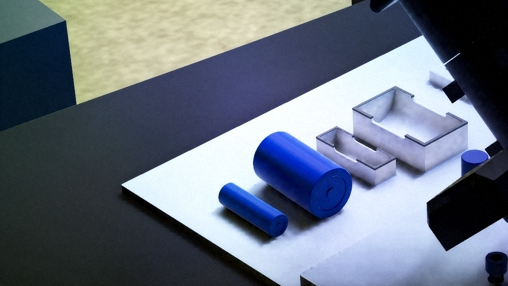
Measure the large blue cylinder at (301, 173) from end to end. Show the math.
True size ≈ 6.6 cm
Edges: (258, 145), (346, 203)
Apparent size = √((346 - 258)² + (203 - 145)²) = 105 px
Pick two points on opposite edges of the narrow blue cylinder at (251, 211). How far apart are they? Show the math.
True size ≈ 1.5 cm
Edges: (246, 220), (259, 199)
Apparent size = √((259 - 246)² + (220 - 199)²) = 25 px
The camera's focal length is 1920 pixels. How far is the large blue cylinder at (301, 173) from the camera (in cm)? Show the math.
Distance from the camera = focal length · true size / apparent size = 1920 · 6.6 / 105 = 120.7 cm
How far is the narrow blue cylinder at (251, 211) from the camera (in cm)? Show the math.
Distance from the camera = focal length · true size / apparent size = 1920 · 1.5 / 25 = 115.2 cm
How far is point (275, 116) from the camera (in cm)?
127.0
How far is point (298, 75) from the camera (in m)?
1.326
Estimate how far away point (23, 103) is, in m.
1.430
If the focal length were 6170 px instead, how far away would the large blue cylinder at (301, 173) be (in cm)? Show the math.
Distance from the camera = focal length · true size / apparent size = 6170 · 6.6 / 105 = 387.8 cm
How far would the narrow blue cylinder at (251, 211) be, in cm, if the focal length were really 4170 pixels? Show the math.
Distance from the camera = focal length · true size / apparent size = 4170 · 1.5 / 25 = 250.2 cm
